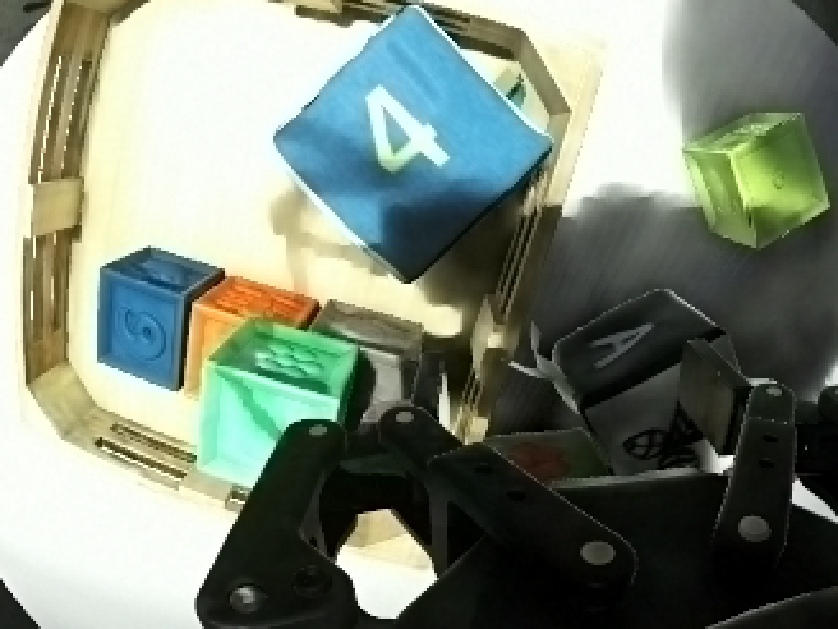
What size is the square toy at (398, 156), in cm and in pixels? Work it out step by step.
Real span ≈ 7.8 cm
Endpoints: (333, 222), (482, 73)
Span in pixels = √((482 − 333)² + (222 − 73)²) = 211 px
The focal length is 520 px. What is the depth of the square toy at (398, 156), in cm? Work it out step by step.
Depth = focal length × real span / span in pixels = 520 × 7.8 / 211 = 19.2 cm
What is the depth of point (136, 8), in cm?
24.1
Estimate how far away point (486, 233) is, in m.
0.276
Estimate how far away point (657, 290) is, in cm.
28.1
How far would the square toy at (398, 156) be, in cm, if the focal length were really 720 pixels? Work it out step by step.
Depth = focal length × real span / span in pixels = 720 × 7.8 / 211 = 26.6 cm
